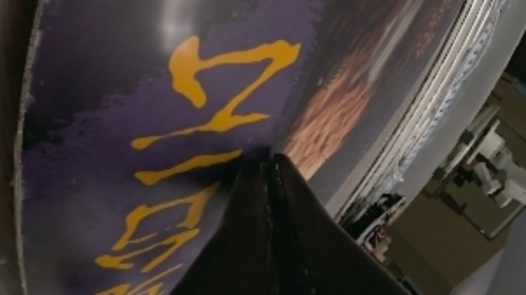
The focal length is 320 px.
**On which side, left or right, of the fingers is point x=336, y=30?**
Right, I think.

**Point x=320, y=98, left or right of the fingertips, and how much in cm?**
Roughly 1.6 cm to the right for point x=320, y=98.

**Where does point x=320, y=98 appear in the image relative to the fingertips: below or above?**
Point x=320, y=98 appears above the fingertips in the image.

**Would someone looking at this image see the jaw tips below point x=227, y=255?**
No.

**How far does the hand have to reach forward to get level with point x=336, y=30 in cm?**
0.8 cm ahead.

